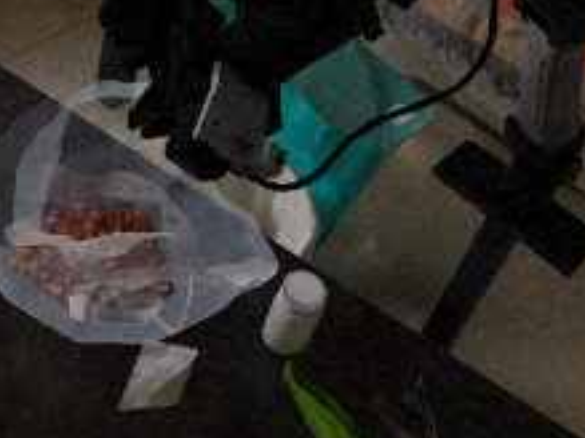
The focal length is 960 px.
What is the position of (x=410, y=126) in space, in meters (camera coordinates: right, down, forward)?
(0.172, -0.136, 1.380)

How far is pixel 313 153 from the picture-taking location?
1.28 meters

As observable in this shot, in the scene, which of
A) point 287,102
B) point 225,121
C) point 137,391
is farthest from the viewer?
point 287,102

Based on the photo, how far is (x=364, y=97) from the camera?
4.996 feet

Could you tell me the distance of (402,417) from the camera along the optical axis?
80.0 cm

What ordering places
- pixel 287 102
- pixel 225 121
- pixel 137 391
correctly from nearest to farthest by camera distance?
pixel 225 121, pixel 137 391, pixel 287 102

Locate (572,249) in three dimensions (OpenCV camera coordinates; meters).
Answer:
(0.329, 0.036, 1.100)

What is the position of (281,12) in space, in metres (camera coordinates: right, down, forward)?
(-0.006, -0.132, 0.603)

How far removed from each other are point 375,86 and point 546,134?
1.705 feet

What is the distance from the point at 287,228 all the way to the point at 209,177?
586 millimetres

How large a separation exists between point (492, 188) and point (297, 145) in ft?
0.92

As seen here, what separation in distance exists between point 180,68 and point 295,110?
599 mm

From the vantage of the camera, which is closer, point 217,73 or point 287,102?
point 217,73

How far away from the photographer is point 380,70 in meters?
1.42

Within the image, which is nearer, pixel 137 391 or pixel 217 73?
pixel 217 73

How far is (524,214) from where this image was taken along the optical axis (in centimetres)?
111.3

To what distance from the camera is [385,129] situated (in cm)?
146.2

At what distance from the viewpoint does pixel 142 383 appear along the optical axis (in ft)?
2.54

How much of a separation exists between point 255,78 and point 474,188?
20.74 inches

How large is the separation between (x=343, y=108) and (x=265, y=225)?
39.9 centimetres

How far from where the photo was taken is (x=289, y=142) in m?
1.28

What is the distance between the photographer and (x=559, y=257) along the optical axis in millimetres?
1101
